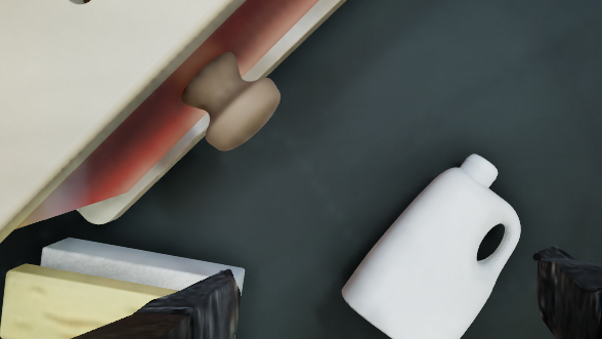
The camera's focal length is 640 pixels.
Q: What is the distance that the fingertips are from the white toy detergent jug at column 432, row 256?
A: 7.5 cm.
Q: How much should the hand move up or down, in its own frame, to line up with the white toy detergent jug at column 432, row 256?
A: Down: 3.7 cm.
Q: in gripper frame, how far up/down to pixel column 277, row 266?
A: Down: 5.8 cm.
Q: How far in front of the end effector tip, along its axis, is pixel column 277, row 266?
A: 8.4 cm.
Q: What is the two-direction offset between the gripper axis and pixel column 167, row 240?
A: Left: 7.6 cm, down: 5.0 cm.
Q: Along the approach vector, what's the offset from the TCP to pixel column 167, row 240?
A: 8.9 cm.
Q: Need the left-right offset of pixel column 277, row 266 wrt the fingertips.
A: Left: 3.3 cm.
